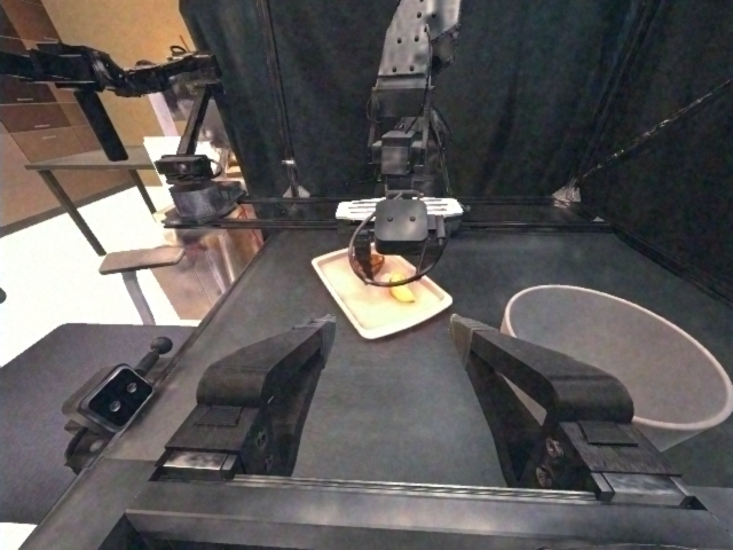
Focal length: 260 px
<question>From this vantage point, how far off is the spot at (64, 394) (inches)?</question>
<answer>24.3 inches</answer>
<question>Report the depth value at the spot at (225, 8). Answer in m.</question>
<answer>0.611 metres</answer>
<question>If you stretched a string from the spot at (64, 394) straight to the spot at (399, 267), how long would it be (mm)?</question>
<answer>847 millimetres</answer>
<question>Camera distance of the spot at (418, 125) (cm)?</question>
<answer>49.3 centimetres</answer>
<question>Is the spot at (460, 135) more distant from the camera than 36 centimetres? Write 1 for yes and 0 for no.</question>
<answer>1</answer>
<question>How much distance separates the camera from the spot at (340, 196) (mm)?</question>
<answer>734 millimetres</answer>
